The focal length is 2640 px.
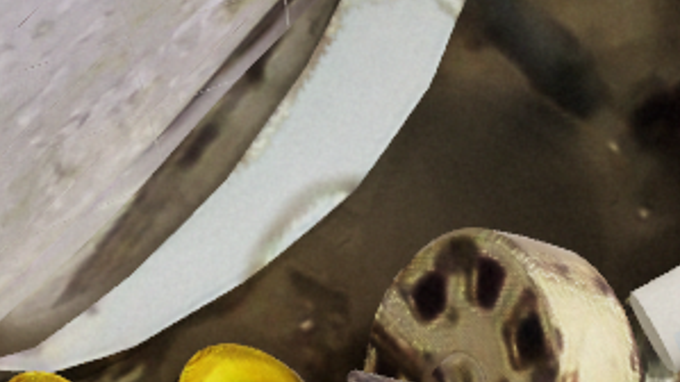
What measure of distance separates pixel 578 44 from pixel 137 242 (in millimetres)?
153

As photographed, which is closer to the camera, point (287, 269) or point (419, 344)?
point (419, 344)

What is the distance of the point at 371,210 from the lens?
2.703 ft

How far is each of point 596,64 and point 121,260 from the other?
162mm

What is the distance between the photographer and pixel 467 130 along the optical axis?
832 millimetres

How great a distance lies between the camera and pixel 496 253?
2.417 ft

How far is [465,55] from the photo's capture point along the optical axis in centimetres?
84.1

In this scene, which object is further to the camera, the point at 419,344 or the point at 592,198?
the point at 592,198

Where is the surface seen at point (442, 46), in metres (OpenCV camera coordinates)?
(0.032, -0.045, 0.831)

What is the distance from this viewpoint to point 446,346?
0.750 meters

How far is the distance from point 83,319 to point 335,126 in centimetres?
10.0

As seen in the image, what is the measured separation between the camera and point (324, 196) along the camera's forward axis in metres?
0.820

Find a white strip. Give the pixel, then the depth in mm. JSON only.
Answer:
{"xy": [358, 64], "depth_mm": 829}

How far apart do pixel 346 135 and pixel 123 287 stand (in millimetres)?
84

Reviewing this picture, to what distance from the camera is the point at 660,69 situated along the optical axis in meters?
0.837

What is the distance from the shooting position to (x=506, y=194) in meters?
0.824

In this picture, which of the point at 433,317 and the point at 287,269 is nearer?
the point at 433,317

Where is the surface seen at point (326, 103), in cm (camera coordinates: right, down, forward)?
(-0.4, -2.7, 82.7)
